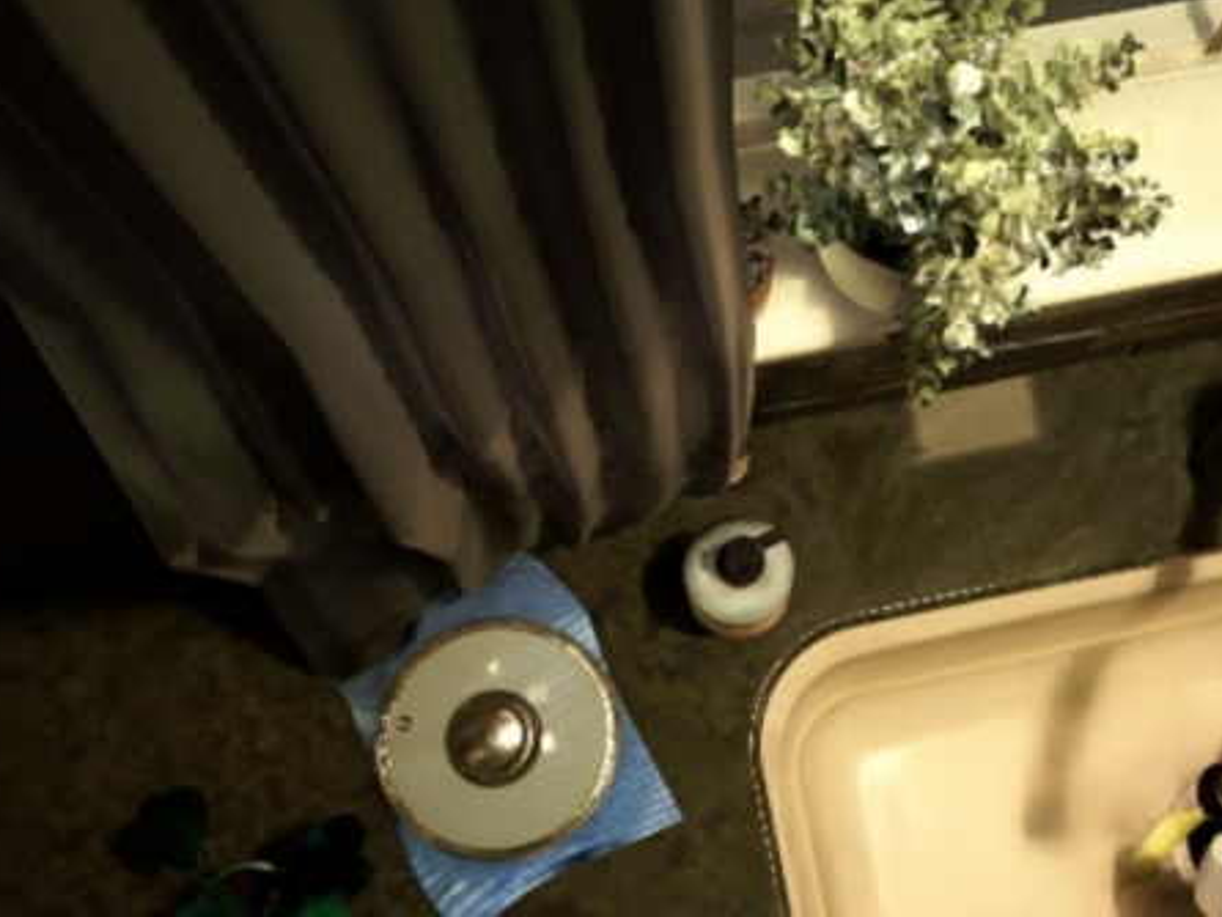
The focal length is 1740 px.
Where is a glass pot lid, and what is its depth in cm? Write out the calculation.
Position in the image: (487, 750)
Endpoints: (373, 739), (619, 739)
Span in the image = 619 - 373 = 246 px
Actual span ≈ 15.6 cm
Depth = focal length · actual span / span in the image = 1740 · 15.6 / 246 = 110.3 cm
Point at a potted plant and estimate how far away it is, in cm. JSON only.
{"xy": [893, 207], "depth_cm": 77.5}
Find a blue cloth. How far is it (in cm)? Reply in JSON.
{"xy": [490, 888], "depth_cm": 110.5}
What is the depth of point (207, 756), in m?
1.121
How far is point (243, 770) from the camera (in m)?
1.119
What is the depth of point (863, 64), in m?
0.751
